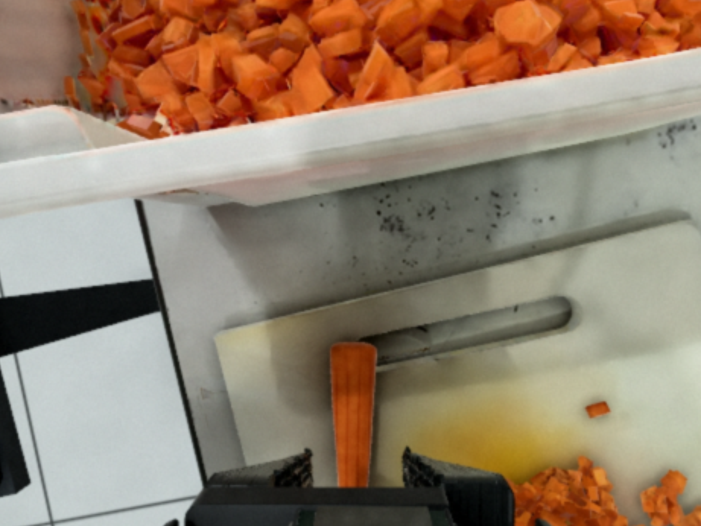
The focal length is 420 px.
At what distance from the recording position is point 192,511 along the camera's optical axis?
0.358 ft

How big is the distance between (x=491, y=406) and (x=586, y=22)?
206 millimetres

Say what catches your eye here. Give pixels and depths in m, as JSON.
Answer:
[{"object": "orange carrot stick", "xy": [347, 377], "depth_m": 0.238}]

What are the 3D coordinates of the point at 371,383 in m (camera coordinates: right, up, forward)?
(0.013, -0.072, 0.244)

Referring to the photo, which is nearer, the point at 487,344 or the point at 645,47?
the point at 645,47

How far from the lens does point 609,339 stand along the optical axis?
252 millimetres

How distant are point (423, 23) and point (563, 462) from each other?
0.26 m

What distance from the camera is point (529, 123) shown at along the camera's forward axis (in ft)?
0.32

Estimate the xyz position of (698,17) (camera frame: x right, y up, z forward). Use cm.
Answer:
(12.5, 8.8, 14.9)

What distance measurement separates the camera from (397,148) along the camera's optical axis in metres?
0.10

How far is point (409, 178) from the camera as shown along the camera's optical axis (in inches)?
10.50

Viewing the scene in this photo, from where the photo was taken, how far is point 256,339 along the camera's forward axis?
0.26 metres

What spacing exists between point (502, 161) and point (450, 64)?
0.463ft

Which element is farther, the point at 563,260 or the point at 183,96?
the point at 563,260

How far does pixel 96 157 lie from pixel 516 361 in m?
0.24

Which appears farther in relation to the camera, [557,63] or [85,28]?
[85,28]

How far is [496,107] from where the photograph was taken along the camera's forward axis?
0.09 meters

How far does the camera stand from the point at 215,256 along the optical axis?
0.889 ft
